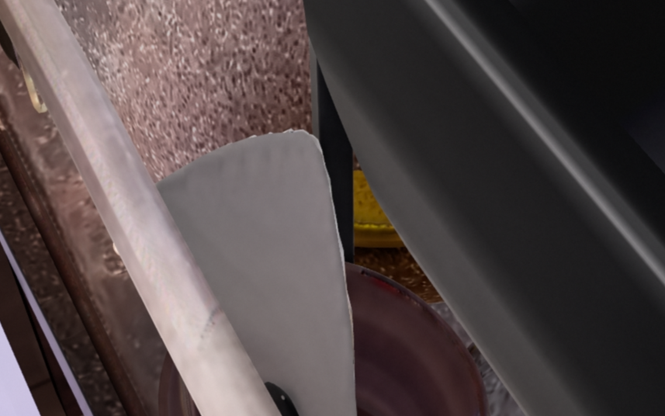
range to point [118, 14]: 0.981 meters
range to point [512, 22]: 0.351 meters
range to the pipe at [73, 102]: 0.523 meters
